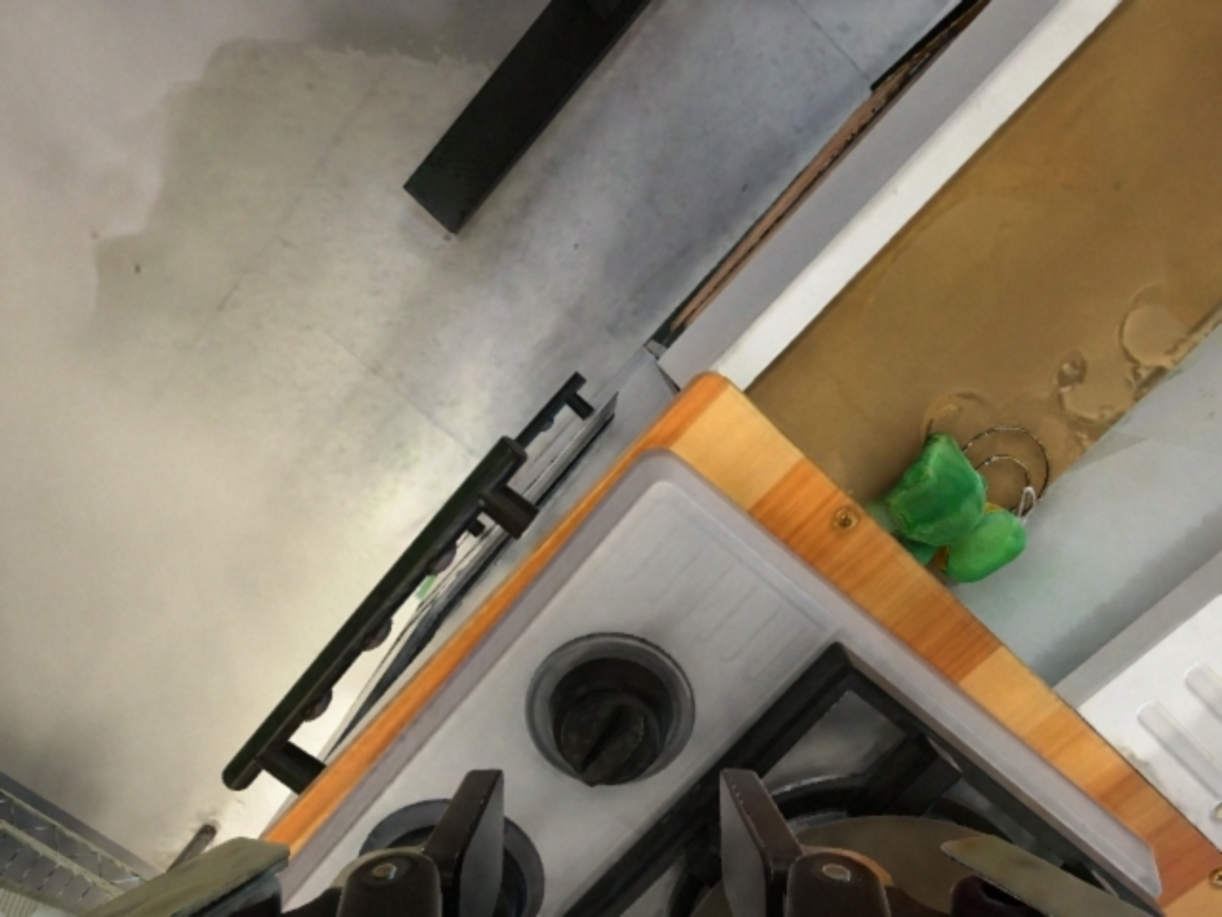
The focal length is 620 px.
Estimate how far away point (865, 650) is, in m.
0.181
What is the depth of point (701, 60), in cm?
67.6
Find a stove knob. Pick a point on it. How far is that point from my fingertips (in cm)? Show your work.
Where the fingertips would meet: at (613, 809), depth ~ 12.6 cm
Stove knob: at (611, 696), depth ~ 16.9 cm
Ahead = object depth - fingertip depth = 16.9 - 12.6 = 4.3 cm
Right of the fingertips ~ 0.0 cm
Down from the fingertips ~ -0.7 cm
Straight-line distance = sqrt(ahead**2 + right**2 + down**2) = sqrt(4.3**2 + 0.0**2 + (-0.7)**2) = 4.4 cm
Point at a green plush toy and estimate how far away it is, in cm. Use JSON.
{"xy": [928, 493], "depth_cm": 25.2}
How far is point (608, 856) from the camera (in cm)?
19.8
